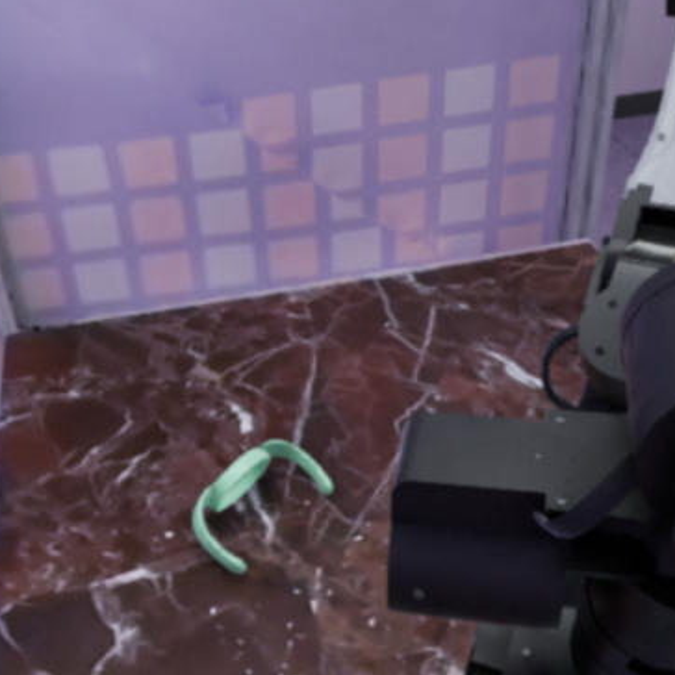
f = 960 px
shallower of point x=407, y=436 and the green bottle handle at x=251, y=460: Point x=407, y=436
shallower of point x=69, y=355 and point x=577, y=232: Point x=69, y=355
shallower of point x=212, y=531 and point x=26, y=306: Point x=212, y=531
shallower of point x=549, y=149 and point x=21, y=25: Point x=21, y=25
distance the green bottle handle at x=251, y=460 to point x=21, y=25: 503mm
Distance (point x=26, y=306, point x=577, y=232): 666mm
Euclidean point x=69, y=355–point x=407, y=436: 756mm
